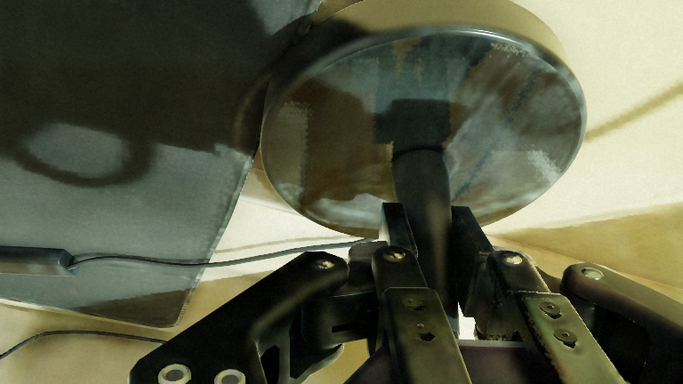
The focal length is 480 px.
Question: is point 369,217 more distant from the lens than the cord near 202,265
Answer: No.

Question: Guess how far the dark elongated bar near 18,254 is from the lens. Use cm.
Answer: 26.8

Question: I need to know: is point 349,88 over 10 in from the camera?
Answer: No.

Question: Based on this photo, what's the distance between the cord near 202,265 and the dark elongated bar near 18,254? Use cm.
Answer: 10.4

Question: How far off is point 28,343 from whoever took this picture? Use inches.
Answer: 14.1

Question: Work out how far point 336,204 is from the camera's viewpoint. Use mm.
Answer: 200

